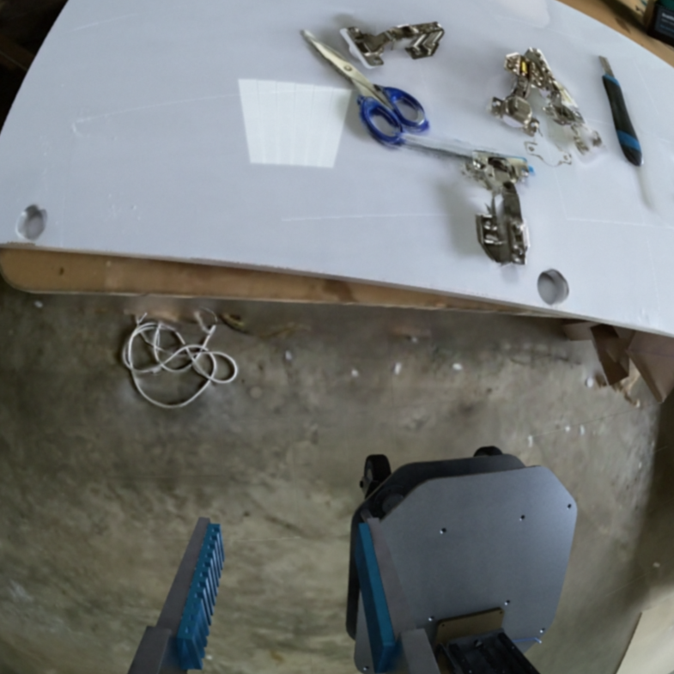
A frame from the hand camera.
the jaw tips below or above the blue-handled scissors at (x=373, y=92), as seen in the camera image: Below
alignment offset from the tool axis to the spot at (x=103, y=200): Left by 17.8 cm, then up by 13.8 cm
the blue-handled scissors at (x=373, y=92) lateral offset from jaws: Right by 7.9 cm
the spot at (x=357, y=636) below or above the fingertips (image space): Below
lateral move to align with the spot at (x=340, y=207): Right by 4.1 cm
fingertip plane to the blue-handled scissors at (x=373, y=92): 29.3 cm
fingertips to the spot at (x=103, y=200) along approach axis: 25.3 cm
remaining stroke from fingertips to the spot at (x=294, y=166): 26.6 cm
